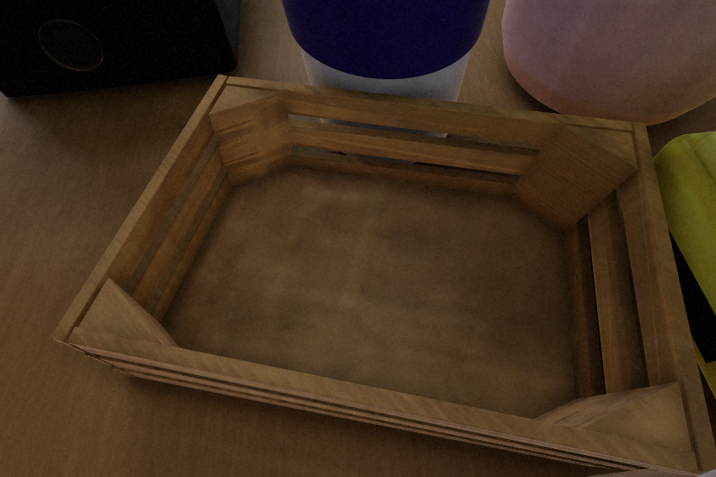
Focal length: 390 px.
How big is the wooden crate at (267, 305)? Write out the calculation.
Physical span ≈ 17.1 cm
Edge pixels: (114, 237), (683, 302)
Span in pixels = √((683 − 114)² + (302 − 237)²) = 573 px
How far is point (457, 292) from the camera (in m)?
0.161
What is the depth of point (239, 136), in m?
0.163
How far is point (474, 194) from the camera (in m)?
0.184
